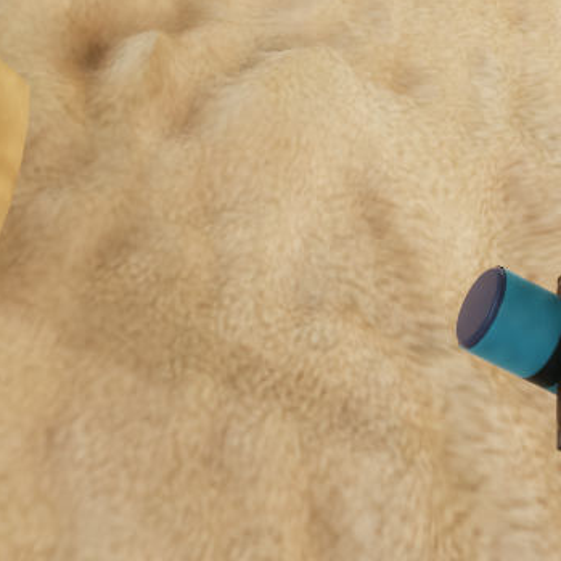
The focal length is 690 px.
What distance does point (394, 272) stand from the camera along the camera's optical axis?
0.511 ft

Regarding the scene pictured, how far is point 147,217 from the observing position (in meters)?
0.137

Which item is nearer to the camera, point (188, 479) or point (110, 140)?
point (188, 479)

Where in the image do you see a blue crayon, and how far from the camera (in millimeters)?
[537, 338], 54 millimeters

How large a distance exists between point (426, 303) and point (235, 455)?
0.056 meters

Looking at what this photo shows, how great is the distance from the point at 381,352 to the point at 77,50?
3.73 inches

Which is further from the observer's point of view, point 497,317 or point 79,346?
point 79,346

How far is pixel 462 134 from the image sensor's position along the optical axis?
17.9 cm

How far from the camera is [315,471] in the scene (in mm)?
125

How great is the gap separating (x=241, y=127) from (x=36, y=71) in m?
0.042

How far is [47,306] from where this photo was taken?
12.1 centimetres

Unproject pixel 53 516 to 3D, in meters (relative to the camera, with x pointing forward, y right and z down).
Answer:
(0.110, -0.033, 0.034)

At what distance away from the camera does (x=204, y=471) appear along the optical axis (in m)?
0.119

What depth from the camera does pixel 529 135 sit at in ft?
0.621

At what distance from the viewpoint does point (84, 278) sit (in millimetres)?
128

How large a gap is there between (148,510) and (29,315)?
0.036m

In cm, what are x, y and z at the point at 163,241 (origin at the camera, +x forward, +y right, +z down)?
(13.4, -2.2, -0.8)
